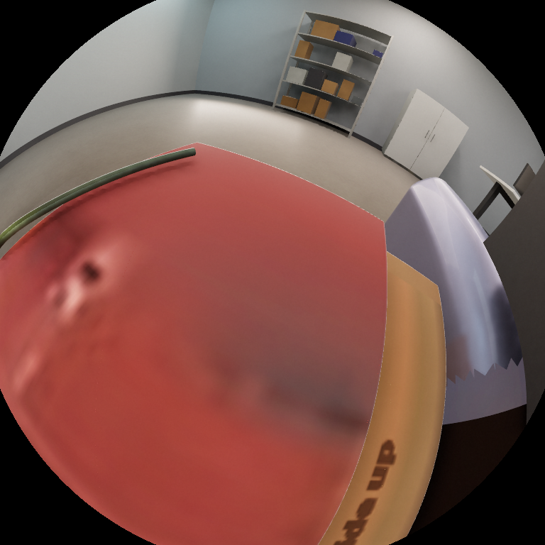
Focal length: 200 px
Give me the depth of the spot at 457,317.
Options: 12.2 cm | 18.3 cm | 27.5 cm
12.2 cm
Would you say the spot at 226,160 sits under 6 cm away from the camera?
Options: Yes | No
No
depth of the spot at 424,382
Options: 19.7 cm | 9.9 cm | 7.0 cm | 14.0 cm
7.0 cm
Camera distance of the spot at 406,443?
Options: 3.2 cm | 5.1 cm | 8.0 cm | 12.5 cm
5.1 cm
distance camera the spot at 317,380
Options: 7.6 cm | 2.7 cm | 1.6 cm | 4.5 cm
4.5 cm
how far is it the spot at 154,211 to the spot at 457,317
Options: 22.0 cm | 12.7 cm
22.0 cm
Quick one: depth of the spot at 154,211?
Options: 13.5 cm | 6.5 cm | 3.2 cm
6.5 cm
